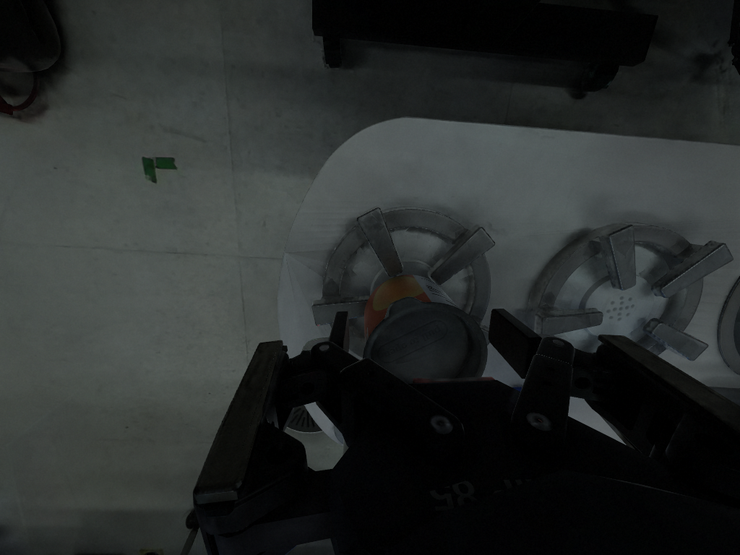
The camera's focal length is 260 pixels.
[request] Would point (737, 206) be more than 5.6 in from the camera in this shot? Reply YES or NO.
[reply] YES.
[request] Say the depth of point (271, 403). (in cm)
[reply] 8.2 cm.
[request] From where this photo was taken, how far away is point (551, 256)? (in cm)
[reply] 20.7 cm.
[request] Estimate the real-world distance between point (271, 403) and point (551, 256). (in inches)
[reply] 8.7 in.
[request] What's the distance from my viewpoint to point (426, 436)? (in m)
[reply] 0.064 m.
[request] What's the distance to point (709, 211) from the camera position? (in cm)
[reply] 19.9 cm.
